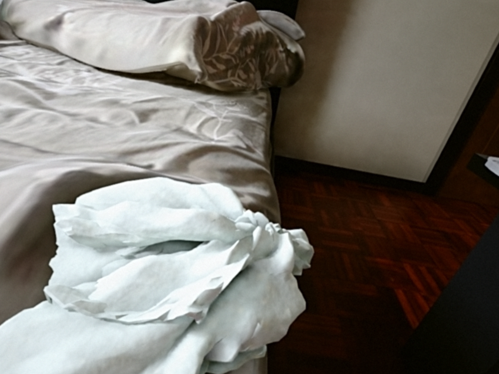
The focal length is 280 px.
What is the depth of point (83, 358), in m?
0.07
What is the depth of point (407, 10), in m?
1.06
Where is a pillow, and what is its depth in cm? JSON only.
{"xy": [182, 47], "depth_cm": 44.7}
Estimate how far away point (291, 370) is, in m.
0.53
